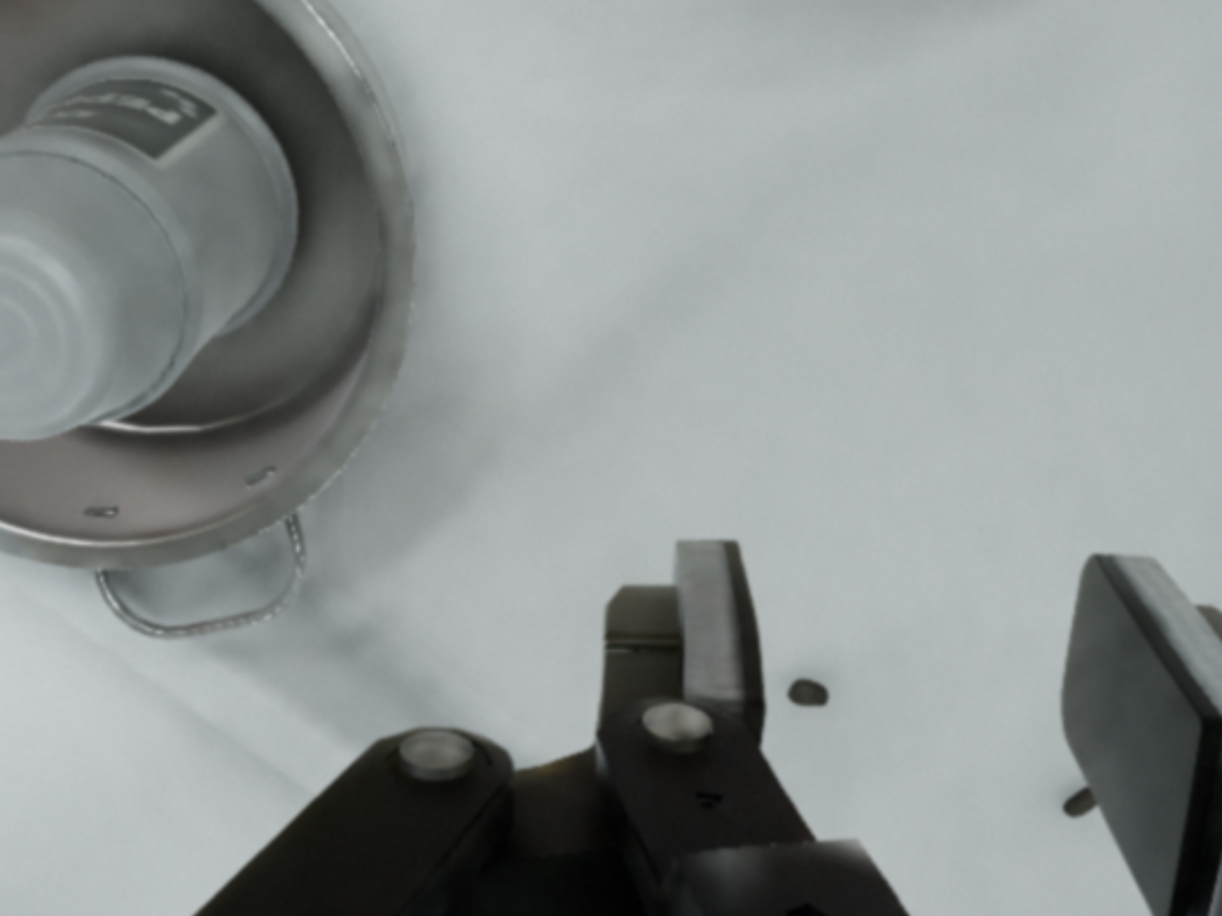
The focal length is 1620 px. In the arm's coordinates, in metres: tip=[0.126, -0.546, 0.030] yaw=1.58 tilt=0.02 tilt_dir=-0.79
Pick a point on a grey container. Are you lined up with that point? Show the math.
Grey container: pixel (38, 223)
Spot straight below the gripper: (809, 336)
Error right in the image ≈ -0.100 m
Error up in the image ≈ 0.032 m
Image right, in the arm's axes = (cos(yaw), sin(yaw)) = (cos(1.58), sin(1.58)) = (-0.009, 1.000)
Image up, in the arm's axes = (-sin(yaw), cos(yaw)) = (-1.000, -0.009)
Move = error right · image right + error up · image up = -0.100 · (-0.009, 1.000) + 0.032 · (-1.000, -0.009) = (-0.031, -0.100) m
New position = tip + move = (0.126, -0.546) + (-0.031, -0.100) = (0.095, -0.646) m
Distance to move = √((-0.031)² + (-0.100)²) = 0.105 m
Lined up (within 0.02 m)? 0.105 ≥ 0.02, so no
